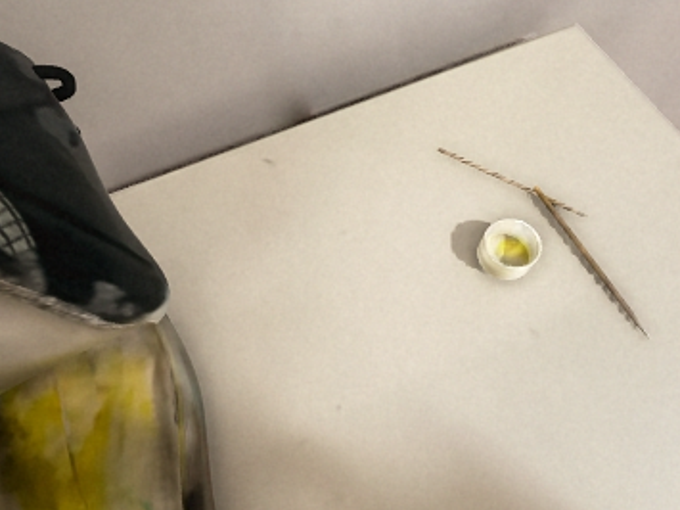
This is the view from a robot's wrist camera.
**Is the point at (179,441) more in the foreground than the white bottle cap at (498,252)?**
Yes.

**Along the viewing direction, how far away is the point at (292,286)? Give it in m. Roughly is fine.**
0.27 m.

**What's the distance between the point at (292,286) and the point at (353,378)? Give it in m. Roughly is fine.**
0.06 m.

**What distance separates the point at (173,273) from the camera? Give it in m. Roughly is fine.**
0.27 m.

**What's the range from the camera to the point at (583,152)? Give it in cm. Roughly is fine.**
30 cm.

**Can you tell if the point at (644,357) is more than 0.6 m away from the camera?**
No.

